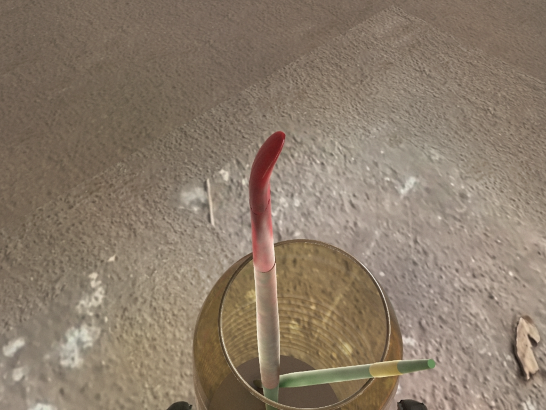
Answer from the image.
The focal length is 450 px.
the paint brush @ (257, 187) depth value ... 17.2 cm
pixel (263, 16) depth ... 80.2 cm
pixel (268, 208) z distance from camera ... 18.7 cm
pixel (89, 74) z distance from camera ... 68.8 cm
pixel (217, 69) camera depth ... 70.7 cm
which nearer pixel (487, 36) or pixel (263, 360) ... Pixel (263, 360)
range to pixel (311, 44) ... 75.7 cm
